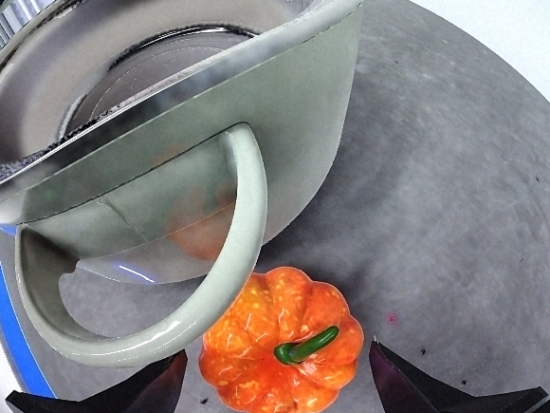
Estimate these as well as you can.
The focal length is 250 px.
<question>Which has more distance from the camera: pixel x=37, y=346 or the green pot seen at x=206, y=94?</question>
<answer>pixel x=37, y=346</answer>
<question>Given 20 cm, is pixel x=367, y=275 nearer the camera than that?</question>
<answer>yes</answer>
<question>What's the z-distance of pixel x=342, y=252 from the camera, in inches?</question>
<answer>about 6.3 in</answer>
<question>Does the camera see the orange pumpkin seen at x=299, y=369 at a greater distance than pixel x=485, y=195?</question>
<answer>no</answer>
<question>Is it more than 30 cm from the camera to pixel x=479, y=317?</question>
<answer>no</answer>
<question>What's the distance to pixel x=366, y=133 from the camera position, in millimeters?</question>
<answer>about 197 mm</answer>
